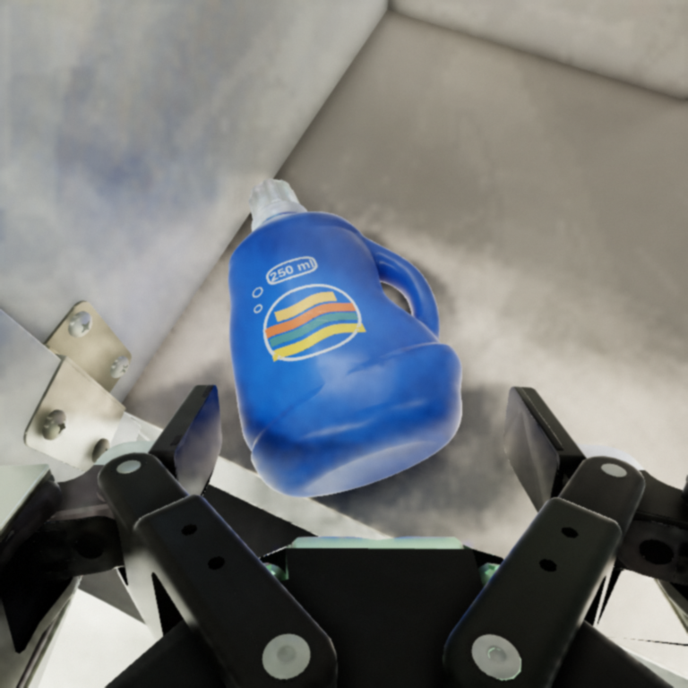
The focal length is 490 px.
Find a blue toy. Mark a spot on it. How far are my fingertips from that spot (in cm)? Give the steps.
Where the fingertips would meet: pixel (361, 397), depth ~ 16.0 cm
Blue toy: pixel (316, 282), depth ~ 16.0 cm
Forward = object depth - fingertip depth = 16.0 - 16.0 = 0.0 cm
Right of the fingertips ~ -1.4 cm
Down from the fingertips ~ -3.7 cm
Straight-line distance = sqrt(forward**2 + right**2 + down**2) = sqrt(0.0**2 + (-1.4)**2 + (-3.7)**2) = 4.0 cm
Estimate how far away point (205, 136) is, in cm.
16.9
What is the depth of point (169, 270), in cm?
18.1
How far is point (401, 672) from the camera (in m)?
0.063
